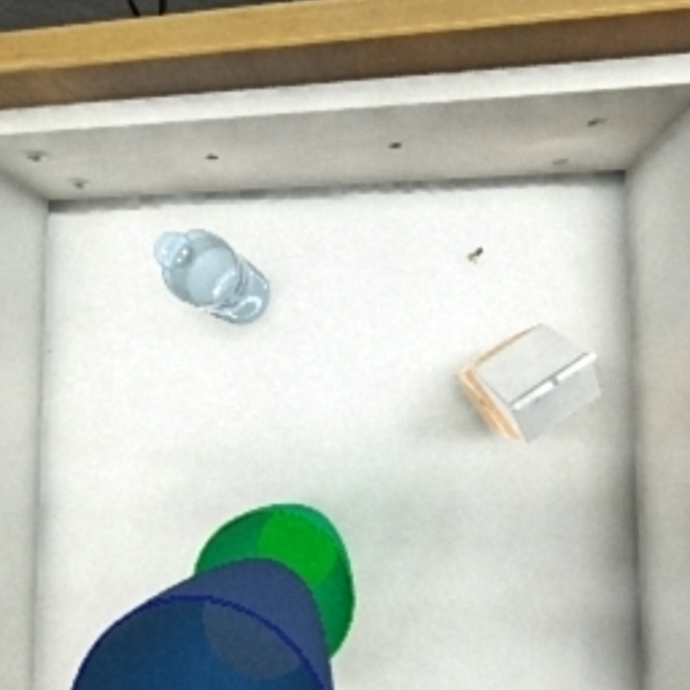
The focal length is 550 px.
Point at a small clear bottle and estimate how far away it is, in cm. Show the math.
Pixel: (187, 273)
Edge pixels: (196, 307), (226, 241)
Apparent size = √((226 − 196)² + (307 − 241)²) = 72 px
Physical size ≈ 3.5 cm
Distance = focal length × physical size / apparent size = 550 × 3.5 / 72 = 26.7 cm
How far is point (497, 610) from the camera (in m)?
0.31
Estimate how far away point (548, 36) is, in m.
0.22
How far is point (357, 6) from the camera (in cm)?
22.0
